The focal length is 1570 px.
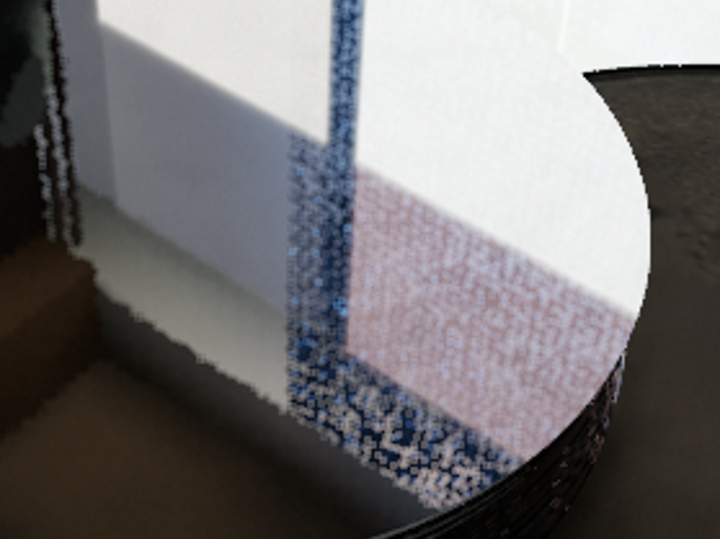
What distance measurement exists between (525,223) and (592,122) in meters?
0.061

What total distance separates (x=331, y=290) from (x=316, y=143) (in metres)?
0.072

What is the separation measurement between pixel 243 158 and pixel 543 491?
0.156 meters

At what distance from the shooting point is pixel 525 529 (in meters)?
0.494

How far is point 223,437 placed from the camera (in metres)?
0.460

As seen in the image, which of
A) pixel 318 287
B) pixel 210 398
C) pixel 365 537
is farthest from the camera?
pixel 318 287

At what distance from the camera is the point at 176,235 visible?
0.518m

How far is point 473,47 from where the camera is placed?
596 mm

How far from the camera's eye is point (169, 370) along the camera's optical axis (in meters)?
0.477

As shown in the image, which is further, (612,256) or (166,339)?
(612,256)

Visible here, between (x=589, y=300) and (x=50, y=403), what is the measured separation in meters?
0.172

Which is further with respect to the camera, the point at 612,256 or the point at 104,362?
the point at 612,256

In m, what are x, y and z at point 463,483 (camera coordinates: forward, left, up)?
(0.452, -0.030, -0.062)

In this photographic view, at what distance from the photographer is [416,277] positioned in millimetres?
509

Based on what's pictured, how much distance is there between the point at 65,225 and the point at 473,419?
0.152 m

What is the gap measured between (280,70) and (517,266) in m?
0.127

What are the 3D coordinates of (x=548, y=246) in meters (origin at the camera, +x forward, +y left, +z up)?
(0.522, -0.063, 0.008)

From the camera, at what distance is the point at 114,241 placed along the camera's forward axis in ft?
1.690

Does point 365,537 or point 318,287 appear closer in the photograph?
point 365,537

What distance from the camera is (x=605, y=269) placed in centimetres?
51.5

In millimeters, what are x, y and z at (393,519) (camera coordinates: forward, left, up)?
(442, -9, -70)

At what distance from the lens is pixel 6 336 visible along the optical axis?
484 millimetres

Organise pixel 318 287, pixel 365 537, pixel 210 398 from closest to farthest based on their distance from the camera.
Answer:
pixel 365 537 → pixel 210 398 → pixel 318 287
